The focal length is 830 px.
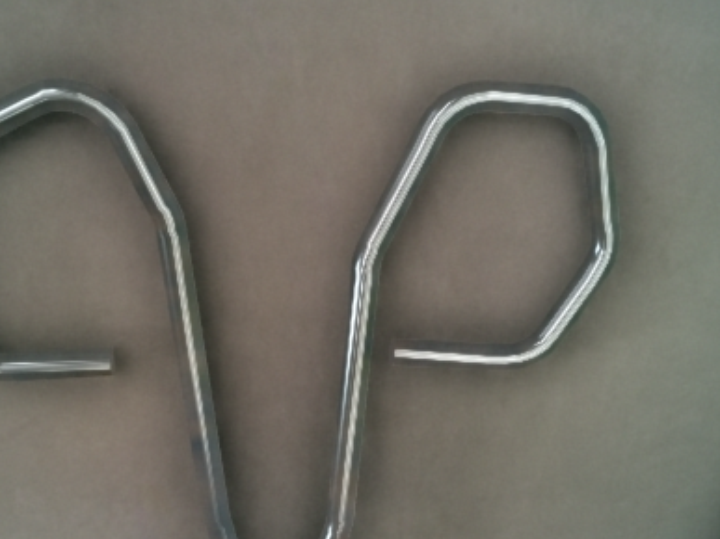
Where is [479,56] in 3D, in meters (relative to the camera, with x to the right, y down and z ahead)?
(0.018, -0.033, 0.129)

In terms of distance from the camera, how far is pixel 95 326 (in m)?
0.13

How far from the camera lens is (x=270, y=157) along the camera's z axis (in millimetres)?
129

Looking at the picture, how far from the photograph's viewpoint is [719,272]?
0.485 feet

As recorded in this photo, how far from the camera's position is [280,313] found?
0.450ft

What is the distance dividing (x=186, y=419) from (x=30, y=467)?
0.03m

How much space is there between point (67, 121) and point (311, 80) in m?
0.04

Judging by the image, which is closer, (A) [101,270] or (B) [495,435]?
(A) [101,270]

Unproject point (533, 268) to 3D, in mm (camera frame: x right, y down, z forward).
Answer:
(29, 0, 142)

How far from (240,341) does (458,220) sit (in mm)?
41

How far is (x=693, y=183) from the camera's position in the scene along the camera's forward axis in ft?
0.47

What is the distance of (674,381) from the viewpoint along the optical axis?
6.04 inches

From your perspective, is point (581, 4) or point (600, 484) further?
point (600, 484)

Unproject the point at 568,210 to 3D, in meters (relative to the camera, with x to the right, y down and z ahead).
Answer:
(0.035, -0.010, 0.140)

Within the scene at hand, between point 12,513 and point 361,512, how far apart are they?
6.1 centimetres

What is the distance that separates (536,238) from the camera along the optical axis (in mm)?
140

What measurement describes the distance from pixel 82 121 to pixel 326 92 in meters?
0.04

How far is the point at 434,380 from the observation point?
0.478 ft

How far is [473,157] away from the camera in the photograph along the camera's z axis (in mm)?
134

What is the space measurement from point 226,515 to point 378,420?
0.03m

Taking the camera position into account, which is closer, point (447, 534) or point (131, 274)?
point (131, 274)
